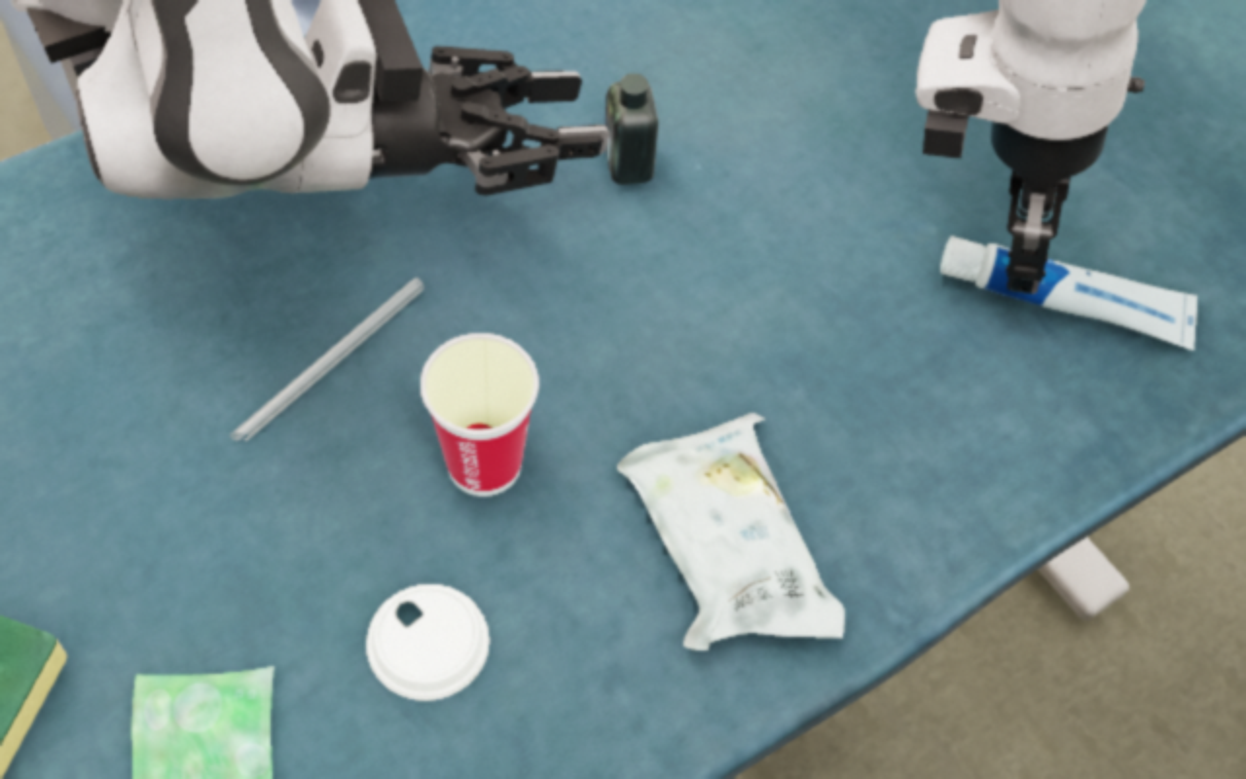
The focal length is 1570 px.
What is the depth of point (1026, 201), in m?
1.06
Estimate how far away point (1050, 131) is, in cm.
99.4
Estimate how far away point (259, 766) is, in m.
0.98
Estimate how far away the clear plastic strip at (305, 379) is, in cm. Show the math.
True span ≈ 17.9 cm
Opposite edges: (235, 440), (421, 282)
Apparent span = √((421 − 235)² + (440 − 282)²) = 244 px
Depth = focal length × true span ÷ apparent span = 1570 × 17.9 ÷ 244 = 115.2 cm
